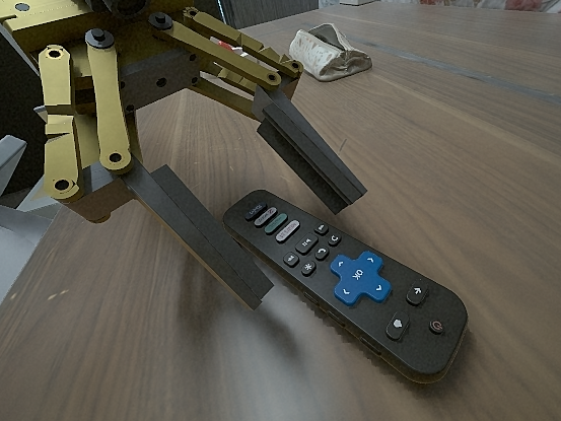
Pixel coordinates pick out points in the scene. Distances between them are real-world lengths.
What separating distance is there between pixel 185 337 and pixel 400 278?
4.45 inches

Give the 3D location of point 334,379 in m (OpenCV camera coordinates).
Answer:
(0.024, 0.072, 0.109)

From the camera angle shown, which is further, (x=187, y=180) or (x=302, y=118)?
(x=187, y=180)

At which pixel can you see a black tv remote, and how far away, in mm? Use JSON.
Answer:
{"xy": [355, 287], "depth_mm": 113}

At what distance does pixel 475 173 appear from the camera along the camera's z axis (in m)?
0.172

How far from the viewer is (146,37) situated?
121 mm

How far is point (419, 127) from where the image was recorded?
226 millimetres

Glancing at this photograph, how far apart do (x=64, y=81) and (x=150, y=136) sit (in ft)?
0.832

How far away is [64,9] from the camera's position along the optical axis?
0.105m

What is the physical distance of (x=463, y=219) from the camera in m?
0.149

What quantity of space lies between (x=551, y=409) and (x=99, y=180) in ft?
0.606

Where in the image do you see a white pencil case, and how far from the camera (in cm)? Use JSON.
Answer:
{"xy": [319, 63], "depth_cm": 35.1}

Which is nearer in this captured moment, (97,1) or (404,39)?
(97,1)

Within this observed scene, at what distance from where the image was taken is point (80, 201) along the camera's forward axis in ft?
0.307

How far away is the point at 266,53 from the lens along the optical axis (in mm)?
132

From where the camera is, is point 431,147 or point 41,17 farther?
point 431,147

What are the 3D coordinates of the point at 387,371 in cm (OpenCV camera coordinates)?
(4.6, 6.8, 10.7)

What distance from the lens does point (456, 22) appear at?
437 millimetres

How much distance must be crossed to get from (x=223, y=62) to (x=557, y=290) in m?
0.195
